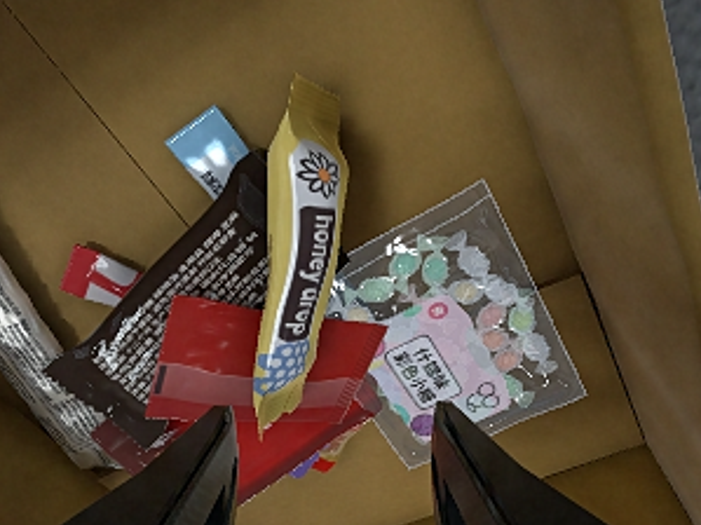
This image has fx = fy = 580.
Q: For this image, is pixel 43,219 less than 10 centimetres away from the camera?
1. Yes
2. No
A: 2
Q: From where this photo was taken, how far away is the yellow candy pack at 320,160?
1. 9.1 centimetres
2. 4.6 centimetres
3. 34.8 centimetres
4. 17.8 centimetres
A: 4
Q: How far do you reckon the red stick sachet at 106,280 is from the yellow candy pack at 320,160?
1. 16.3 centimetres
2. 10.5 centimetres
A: 2
